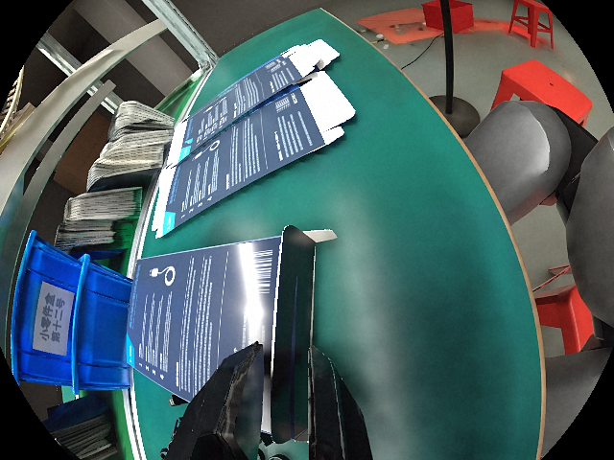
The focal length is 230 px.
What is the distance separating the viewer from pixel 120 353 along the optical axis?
0.465 ft

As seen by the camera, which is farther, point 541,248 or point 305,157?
point 541,248

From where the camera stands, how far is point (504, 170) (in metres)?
0.131

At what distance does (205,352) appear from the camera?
9.7 centimetres

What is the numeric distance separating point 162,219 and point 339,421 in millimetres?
221

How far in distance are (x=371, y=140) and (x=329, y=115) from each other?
0.134 feet

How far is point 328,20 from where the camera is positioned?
0.281 m

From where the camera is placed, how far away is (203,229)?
0.530 feet

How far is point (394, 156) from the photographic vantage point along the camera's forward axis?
11.8 centimetres

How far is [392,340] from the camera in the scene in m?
0.083

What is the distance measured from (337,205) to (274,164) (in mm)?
56

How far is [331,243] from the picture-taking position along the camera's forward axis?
0.113 meters

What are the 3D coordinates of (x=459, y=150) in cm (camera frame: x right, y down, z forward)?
(8.6, -4.5, 10.2)

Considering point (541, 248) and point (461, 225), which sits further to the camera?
point (541, 248)

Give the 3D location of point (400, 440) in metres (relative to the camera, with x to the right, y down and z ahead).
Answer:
(0.040, 0.090, 0.061)

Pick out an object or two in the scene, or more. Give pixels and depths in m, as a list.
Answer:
- blue plastic bin [59,289]: 0.101 m
- dark blue flat carton [302,62]: 0.197 m

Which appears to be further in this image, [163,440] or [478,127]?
[478,127]

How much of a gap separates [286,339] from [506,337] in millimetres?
93
